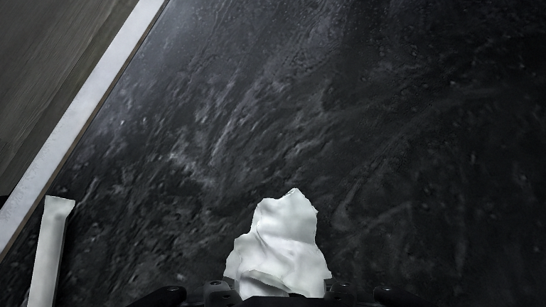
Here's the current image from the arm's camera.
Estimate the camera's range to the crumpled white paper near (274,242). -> 15.6 centimeters.
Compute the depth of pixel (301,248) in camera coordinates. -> 15.5 centimeters.
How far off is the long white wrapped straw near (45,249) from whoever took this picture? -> 17.6 centimeters.
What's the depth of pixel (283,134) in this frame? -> 21.3 centimeters.
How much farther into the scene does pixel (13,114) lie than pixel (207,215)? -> 78.2 centimeters.
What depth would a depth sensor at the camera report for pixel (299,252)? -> 15.3 centimeters.
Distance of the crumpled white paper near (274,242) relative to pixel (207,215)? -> 6.4 centimeters.
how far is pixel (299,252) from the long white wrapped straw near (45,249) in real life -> 15.2 centimeters.
